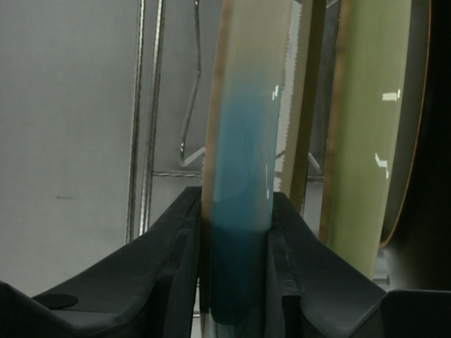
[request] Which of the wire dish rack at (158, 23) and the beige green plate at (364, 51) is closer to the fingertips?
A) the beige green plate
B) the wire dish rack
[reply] A
